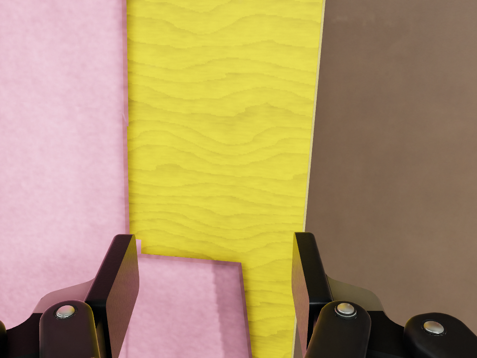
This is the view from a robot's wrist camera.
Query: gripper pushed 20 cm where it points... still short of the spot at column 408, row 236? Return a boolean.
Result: False
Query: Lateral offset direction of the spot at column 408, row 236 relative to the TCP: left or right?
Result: Hmm, right.
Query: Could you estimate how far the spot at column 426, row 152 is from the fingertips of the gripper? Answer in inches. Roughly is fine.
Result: Around 8 in to the spot at column 426, row 152.
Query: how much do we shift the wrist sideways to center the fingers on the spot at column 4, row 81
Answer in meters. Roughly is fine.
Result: 0.10 m to the left or so.
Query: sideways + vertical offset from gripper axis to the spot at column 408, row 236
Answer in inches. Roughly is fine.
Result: It's 5 in to the right and 3 in down in the gripper's frame.
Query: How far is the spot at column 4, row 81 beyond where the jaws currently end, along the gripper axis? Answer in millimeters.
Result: 87 mm.
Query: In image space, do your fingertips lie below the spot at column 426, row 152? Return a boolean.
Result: True.
